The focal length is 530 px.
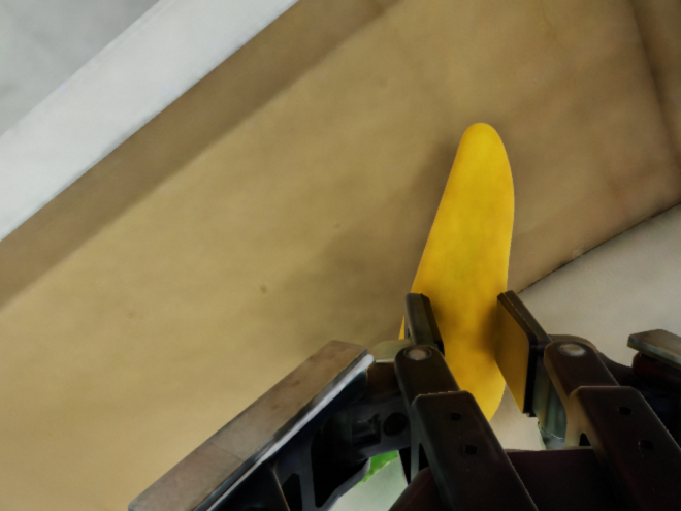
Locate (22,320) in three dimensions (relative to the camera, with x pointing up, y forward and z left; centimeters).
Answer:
(-2.1, 18.1, 10.5)

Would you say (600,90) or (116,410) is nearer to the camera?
(600,90)

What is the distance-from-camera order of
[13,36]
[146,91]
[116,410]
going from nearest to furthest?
[146,91] → [116,410] → [13,36]

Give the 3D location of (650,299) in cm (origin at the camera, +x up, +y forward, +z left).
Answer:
(-1.6, 18.4, -11.0)

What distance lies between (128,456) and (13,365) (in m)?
0.065

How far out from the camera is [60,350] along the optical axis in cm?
19.1

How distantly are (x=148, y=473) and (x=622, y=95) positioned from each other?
0.242 metres

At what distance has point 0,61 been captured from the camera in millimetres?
587

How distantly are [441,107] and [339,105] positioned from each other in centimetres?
3.3

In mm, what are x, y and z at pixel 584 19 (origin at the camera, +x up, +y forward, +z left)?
(71, 158, -73)

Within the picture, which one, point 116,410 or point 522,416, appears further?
point 116,410

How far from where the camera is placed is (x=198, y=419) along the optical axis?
0.225 meters

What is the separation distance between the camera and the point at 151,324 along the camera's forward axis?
19.1cm

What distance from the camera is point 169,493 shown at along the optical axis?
81mm

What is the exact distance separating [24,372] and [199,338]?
0.061 m

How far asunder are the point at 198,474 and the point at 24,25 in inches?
25.18

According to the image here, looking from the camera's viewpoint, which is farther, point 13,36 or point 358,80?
point 13,36

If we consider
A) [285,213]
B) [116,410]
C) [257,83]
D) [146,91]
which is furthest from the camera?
[116,410]

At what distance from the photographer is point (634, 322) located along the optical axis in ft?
0.597

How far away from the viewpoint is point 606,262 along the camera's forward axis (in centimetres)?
20.9

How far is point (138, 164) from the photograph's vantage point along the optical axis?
159mm

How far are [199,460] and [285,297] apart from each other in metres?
0.111

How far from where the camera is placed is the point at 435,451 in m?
0.088
